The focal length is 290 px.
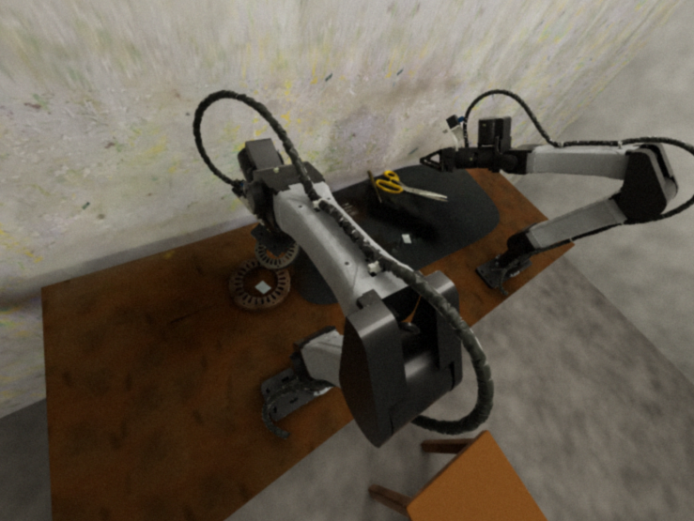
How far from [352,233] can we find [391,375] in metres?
0.114

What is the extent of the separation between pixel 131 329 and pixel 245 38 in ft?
1.852

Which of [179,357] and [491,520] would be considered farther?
[491,520]

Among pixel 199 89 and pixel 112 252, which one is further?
pixel 112 252

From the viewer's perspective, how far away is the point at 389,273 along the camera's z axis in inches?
9.19

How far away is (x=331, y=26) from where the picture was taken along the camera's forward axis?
0.494 metres

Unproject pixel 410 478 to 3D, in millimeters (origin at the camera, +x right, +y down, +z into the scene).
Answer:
(253, 813, 1176)

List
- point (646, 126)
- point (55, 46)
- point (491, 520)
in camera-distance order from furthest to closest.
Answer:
point (646, 126) → point (491, 520) → point (55, 46)

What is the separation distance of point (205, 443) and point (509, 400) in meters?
1.383

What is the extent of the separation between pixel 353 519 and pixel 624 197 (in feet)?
4.123

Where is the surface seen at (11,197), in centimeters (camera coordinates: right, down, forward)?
(-54.9, -11.1, 48.3)

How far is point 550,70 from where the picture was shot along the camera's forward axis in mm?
1012

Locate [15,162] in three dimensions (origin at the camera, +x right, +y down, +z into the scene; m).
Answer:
(-0.505, -0.156, 0.444)

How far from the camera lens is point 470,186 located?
100.5 centimetres

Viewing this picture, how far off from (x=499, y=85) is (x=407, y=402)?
1109 millimetres

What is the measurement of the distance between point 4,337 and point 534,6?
1595 millimetres

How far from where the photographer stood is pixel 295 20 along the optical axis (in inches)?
18.02

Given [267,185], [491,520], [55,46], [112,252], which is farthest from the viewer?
[491,520]

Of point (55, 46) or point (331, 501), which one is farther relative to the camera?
point (331, 501)

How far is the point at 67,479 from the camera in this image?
466mm

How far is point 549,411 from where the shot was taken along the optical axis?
1.411 metres

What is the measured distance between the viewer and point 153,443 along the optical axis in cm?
50.3

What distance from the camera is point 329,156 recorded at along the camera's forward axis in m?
0.785
